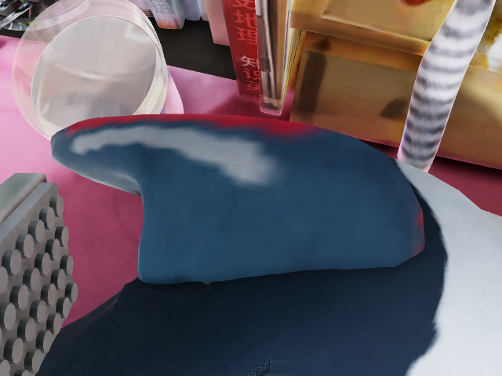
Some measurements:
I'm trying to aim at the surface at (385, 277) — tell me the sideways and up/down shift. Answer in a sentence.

You'd go 0.6in right and 0.7in down.

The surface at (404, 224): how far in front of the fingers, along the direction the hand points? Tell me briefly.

0.3in more.

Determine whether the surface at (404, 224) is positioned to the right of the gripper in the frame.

yes

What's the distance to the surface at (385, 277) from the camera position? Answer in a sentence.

The camera is 4.4in from the surface at (385, 277).

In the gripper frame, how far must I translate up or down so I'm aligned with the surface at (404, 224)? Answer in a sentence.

Move 0.3in down.

